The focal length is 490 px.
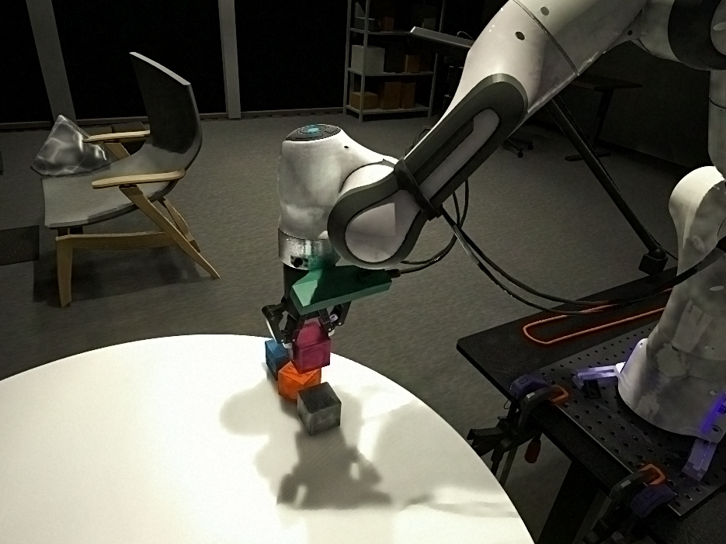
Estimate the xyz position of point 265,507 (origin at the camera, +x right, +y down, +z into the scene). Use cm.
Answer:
(-13.4, 32.4, 67.4)

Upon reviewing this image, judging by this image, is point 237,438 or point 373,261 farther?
point 237,438

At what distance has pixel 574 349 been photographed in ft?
3.235

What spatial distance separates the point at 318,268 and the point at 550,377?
20.08 inches

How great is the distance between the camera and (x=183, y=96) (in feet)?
7.039

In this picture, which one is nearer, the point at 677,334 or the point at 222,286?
the point at 677,334

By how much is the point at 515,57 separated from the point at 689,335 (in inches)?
19.81

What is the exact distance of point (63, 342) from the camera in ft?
6.735

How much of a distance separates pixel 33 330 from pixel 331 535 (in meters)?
2.009

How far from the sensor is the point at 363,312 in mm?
2371

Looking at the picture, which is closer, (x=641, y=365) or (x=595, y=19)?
(x=595, y=19)

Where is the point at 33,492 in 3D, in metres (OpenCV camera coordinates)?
(-0.449, 0.301, 0.673)

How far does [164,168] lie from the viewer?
238.5cm

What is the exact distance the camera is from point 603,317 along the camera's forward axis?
1091 mm

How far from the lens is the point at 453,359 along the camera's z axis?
2.109 meters

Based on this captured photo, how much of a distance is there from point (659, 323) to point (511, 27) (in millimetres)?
538

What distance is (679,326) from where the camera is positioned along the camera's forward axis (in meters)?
0.714
